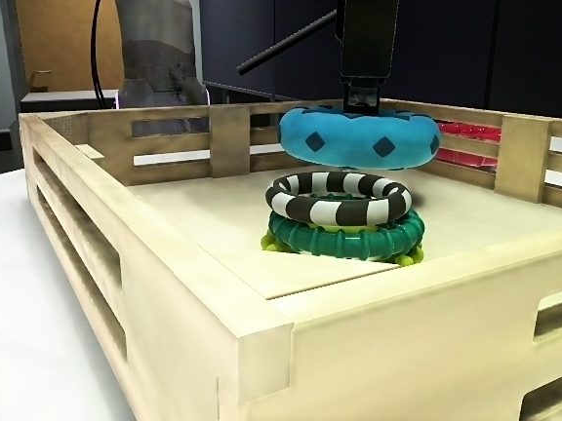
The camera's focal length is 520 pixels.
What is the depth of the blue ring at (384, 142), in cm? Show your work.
Physical size ≈ 9.2 cm
Edges: (277, 133), (440, 143)
Size in pixels = √((440 − 277)² + (143 − 133)²) = 163 px
Distance from the camera = focal length × physical size ÷ size in pixels = 520 × 9.2 ÷ 163 = 29.3 cm
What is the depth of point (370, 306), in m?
0.077
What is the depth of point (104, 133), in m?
0.338
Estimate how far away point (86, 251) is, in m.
0.162
